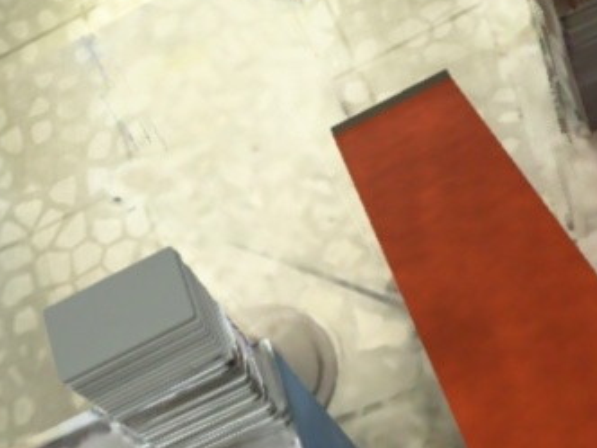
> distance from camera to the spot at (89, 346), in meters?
1.56m
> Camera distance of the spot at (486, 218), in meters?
2.01m
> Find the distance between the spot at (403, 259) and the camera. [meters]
2.03m
